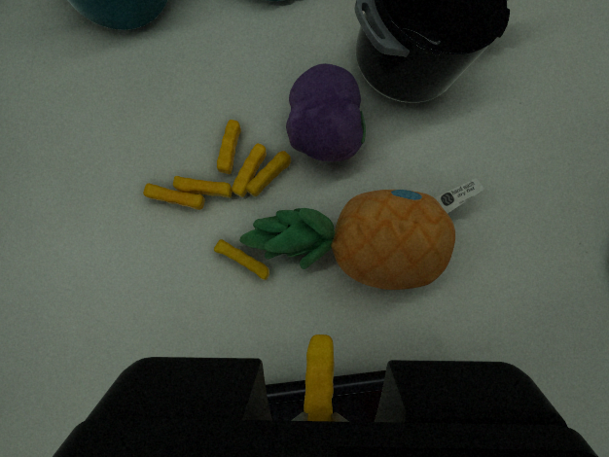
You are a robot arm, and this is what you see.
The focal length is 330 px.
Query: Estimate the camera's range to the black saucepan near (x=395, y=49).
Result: 263 mm from the camera.
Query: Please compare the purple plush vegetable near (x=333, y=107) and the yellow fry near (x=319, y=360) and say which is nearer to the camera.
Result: That's the yellow fry.
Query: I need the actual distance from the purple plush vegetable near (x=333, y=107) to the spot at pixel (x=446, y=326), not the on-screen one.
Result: Roughly 222 mm in a straight line.
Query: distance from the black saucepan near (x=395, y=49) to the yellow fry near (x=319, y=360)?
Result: The distance is about 240 mm.
